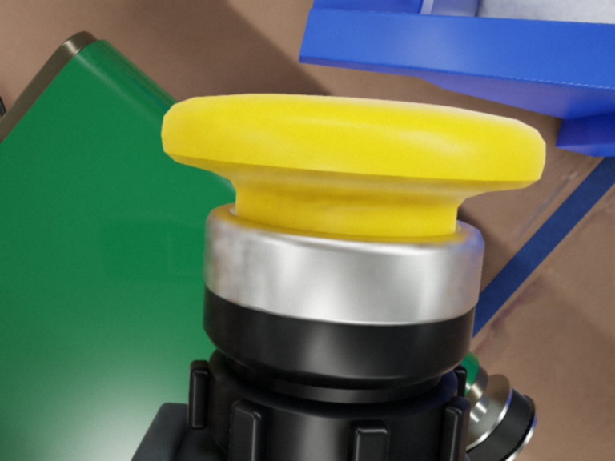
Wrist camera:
In the depth comparison of the yellow-capped button at (325, 201) and the spot at (131, 43), the closer one is the yellow-capped button at (325, 201).
The spot at (162, 26) sits deeper in the scene than the spot at (592, 62), by 110 mm.
The camera depth at the spot at (192, 290) is 188 mm.
The straight-line distance between the yellow-capped button at (325, 201) and the spot at (192, 290) is 136 mm.
The spot at (215, 395) has a depth from the camera of 66 mm.
The distance between the lens and the spot at (255, 170) is 53 mm.
The camera depth at the spot at (54, 353) is 190 mm.
